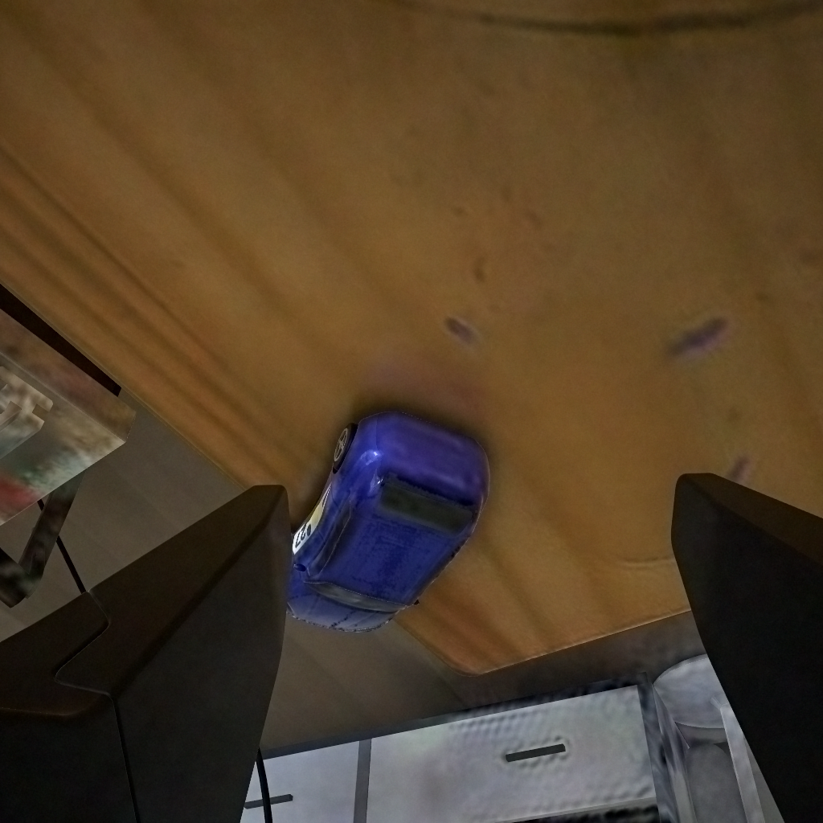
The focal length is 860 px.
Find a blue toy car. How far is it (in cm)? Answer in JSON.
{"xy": [352, 568], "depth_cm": 18.2}
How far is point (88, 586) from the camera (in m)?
1.858
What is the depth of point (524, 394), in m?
0.178
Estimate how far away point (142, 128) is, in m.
0.141
